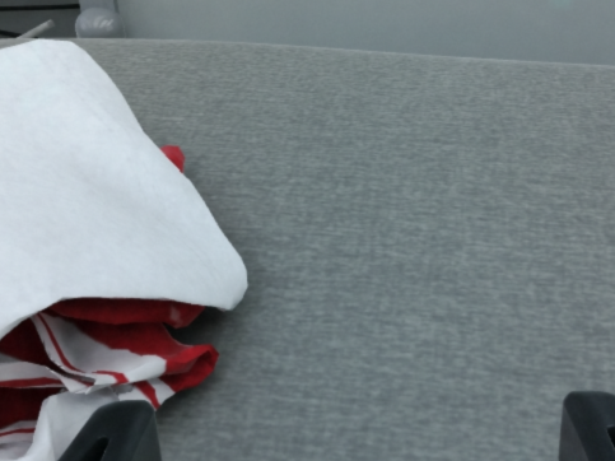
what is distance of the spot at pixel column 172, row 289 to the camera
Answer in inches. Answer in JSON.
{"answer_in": 9.7}

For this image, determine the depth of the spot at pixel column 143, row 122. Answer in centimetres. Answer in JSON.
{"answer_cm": 38.2}

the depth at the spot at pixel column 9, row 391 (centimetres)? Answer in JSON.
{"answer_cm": 25.2}

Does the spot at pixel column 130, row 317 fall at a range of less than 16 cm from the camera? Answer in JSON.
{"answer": false}

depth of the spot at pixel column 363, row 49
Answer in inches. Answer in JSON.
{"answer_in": 27.4}

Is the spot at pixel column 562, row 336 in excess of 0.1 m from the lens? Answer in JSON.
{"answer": true}

